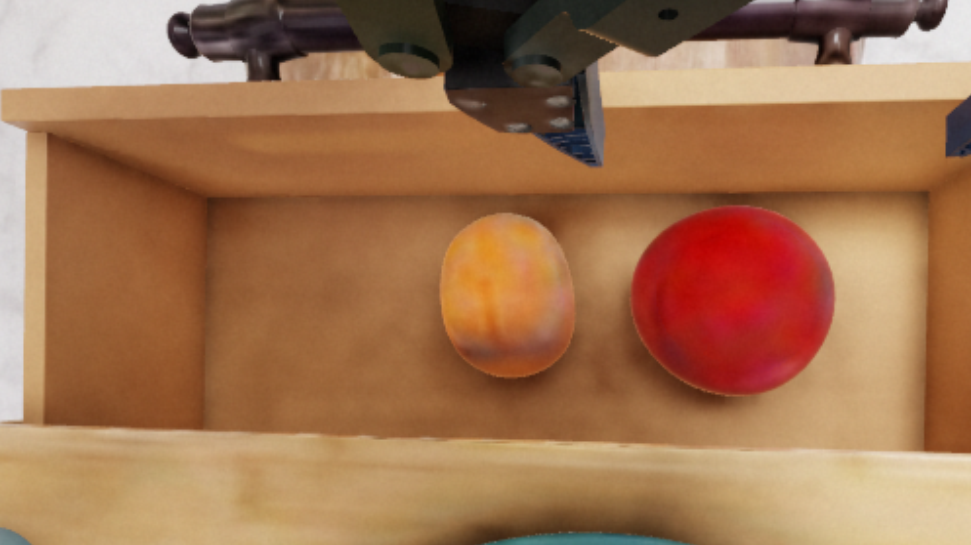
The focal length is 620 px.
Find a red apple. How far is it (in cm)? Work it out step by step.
Position in the image: (760, 323)
Edge pixels: (631, 300), (836, 300)
Size in the image = 836 - 631 = 205 px
Physical size ≈ 8.1 cm
Depth = focal length · physical size / size in the image = 620 · 8.1 / 205 = 24.5 cm
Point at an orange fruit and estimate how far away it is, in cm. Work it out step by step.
Position in the image: (483, 297)
Edge pixels: (506, 213), (506, 377)
Size in the image = 377 - 213 = 164 px
Physical size ≈ 7.1 cm
Depth = focal length · physical size / size in the image = 620 · 7.1 / 164 = 26.8 cm
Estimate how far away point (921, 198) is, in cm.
28.4
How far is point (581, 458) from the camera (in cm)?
19.1
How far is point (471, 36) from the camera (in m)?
0.100
